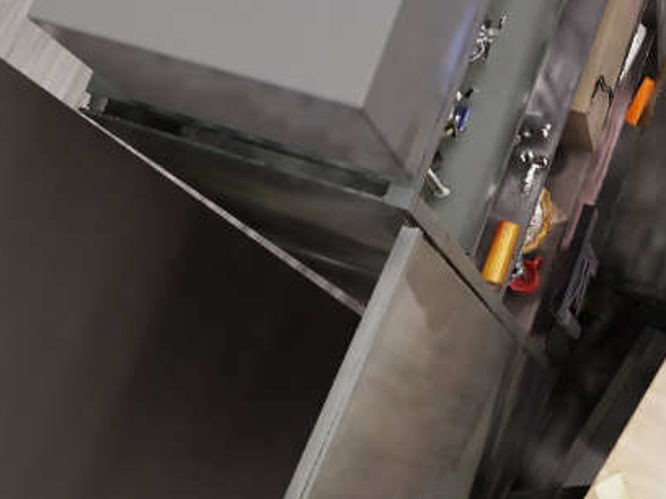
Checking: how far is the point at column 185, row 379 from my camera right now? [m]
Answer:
2.12
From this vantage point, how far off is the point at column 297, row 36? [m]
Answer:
1.16
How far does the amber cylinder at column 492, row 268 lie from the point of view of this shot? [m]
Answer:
2.05
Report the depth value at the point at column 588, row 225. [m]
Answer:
2.47
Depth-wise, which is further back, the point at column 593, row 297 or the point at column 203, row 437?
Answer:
point at column 593, row 297
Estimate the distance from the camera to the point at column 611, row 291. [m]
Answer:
3.12
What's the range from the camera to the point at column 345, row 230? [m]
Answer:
1.71
